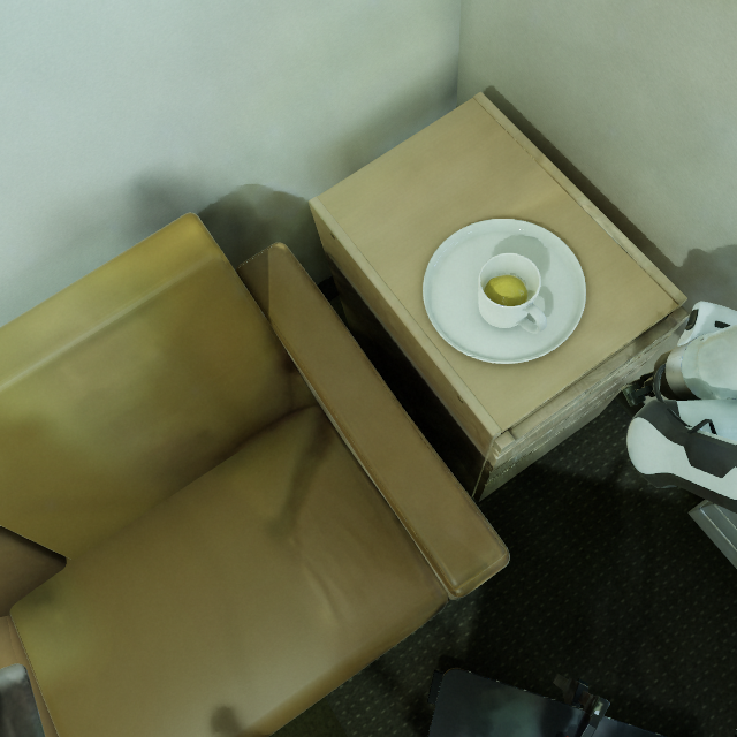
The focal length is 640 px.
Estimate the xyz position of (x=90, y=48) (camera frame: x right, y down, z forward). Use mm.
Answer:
(-397, -456, 910)

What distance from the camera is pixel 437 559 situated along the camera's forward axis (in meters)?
0.97

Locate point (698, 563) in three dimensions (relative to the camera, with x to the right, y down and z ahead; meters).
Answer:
(0.807, 0.477, 1.557)

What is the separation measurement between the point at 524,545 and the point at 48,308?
121.9 centimetres

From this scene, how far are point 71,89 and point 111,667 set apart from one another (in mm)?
998

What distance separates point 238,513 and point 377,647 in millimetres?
365

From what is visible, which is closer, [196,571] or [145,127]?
[145,127]

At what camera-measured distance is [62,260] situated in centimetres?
119.0

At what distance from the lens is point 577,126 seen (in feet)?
3.87

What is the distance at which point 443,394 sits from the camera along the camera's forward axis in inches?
44.13

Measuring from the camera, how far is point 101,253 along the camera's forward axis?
4.050ft

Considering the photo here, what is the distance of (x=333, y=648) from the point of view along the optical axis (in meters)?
1.16

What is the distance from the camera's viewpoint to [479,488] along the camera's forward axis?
143.0 cm

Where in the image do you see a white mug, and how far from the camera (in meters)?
[523, 273], 0.997 meters

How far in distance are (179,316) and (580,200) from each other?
71.0 centimetres

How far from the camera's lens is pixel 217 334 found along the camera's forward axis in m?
1.09

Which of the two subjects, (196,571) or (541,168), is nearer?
(541,168)

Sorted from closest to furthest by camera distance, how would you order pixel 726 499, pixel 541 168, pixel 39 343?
pixel 726 499 < pixel 39 343 < pixel 541 168
